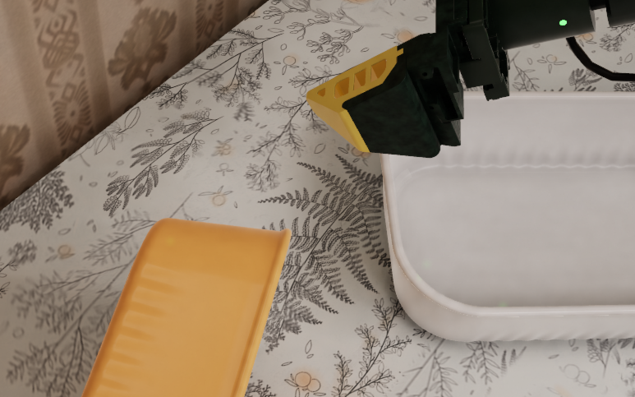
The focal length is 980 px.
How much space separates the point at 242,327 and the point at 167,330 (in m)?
0.034

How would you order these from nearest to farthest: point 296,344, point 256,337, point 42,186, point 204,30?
point 256,337, point 296,344, point 42,186, point 204,30

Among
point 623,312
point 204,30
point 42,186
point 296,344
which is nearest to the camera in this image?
point 623,312

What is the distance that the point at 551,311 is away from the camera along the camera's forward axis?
56.7cm

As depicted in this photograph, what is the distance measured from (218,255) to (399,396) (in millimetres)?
199

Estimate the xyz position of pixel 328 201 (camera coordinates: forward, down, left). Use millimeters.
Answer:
(674, 2, -7)

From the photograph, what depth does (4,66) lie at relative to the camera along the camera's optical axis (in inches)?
22.91

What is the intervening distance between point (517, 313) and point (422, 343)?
0.080m

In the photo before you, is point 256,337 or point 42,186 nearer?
point 256,337

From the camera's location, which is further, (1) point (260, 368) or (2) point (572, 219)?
(2) point (572, 219)

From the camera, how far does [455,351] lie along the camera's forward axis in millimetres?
623

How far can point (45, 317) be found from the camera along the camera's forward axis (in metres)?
0.605

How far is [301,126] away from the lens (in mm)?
707

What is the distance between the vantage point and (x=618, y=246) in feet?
2.216

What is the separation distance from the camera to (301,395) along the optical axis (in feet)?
1.953

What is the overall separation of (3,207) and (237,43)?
8.36 inches

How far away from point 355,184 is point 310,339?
123 mm

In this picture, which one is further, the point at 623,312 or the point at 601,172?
the point at 601,172

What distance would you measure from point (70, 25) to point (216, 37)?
184 millimetres

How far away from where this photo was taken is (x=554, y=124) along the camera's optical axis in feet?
2.227

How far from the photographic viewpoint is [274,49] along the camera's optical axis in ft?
2.441

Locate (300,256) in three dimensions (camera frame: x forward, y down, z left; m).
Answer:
(0.648, 0.038, 0.011)

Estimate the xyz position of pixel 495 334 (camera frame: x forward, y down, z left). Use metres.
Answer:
(0.608, 0.084, -0.109)
